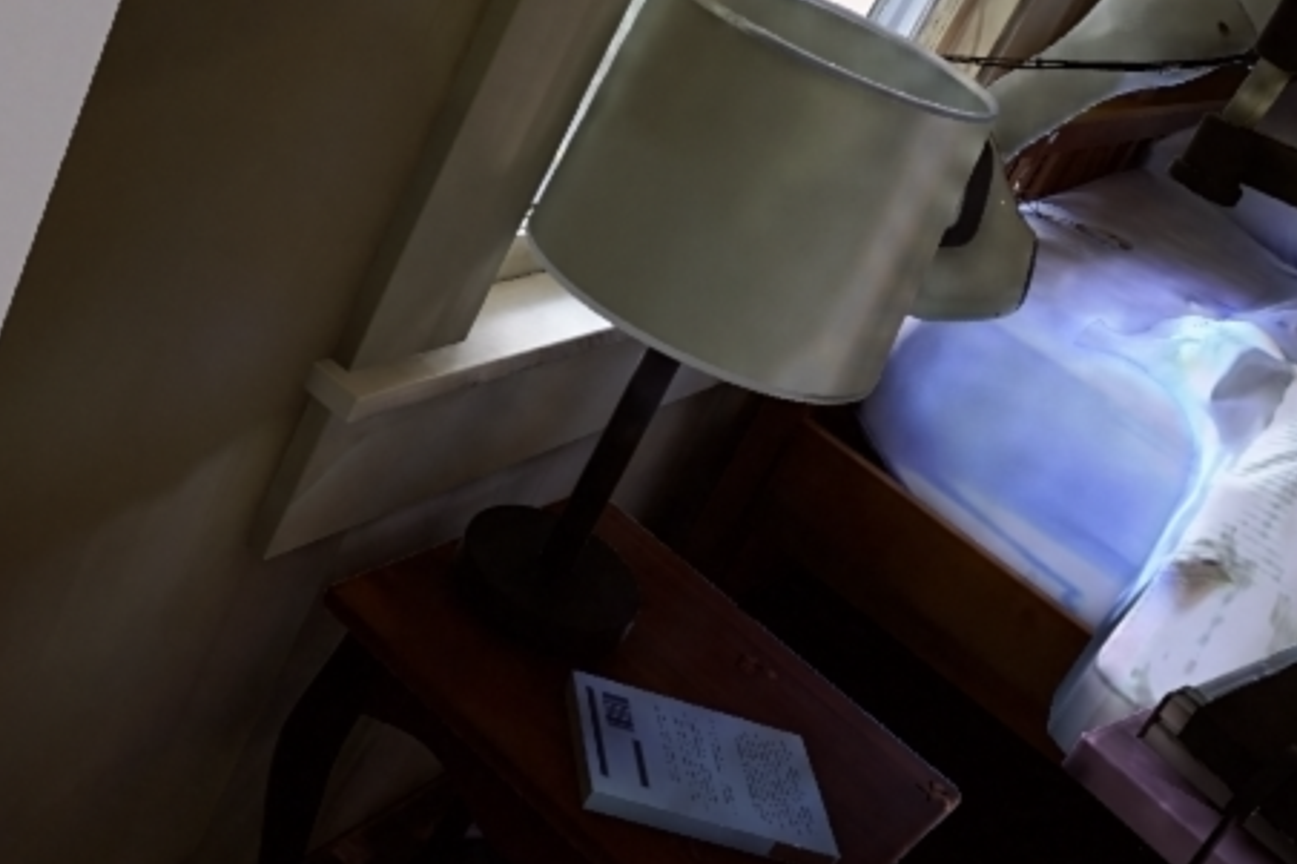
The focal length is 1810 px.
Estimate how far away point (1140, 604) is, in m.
1.669
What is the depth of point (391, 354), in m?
1.272
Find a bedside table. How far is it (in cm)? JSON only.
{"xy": [704, 641], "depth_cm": 149.1}
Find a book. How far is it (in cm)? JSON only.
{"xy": [713, 776], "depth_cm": 130.6}
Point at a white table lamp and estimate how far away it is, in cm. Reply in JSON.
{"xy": [704, 236], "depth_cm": 117.7}
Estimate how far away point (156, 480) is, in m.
1.156
